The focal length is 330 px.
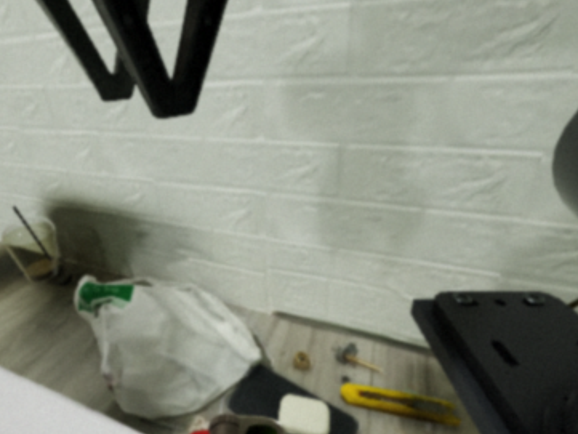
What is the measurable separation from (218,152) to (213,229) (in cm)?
13.4

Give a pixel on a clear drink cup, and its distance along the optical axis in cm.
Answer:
(26, 241), 56.0 cm

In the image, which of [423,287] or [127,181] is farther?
[127,181]

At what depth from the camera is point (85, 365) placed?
0.464m

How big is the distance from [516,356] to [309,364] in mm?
359

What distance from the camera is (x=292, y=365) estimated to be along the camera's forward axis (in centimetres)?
50.0

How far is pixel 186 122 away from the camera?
0.461m

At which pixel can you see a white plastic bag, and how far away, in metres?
(152, 369), 0.406 metres

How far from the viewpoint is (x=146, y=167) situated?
0.514 m

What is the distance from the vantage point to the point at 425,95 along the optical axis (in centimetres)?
38.5

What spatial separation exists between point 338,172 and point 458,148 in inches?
5.20

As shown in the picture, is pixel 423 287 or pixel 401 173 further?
pixel 423 287

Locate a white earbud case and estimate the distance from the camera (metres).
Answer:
(309, 425), 0.397 metres

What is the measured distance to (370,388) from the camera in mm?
464

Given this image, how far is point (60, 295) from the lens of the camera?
0.592 metres

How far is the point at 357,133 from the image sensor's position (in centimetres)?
41.7

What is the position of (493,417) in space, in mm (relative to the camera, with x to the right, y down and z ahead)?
(83, 85, 162)

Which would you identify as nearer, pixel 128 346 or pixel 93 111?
pixel 128 346

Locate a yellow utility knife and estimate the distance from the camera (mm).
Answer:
[385,401], 455 mm

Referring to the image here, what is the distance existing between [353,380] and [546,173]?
1.116 feet

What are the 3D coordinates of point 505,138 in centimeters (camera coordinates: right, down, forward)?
(21.8, -8.5, 38.9)
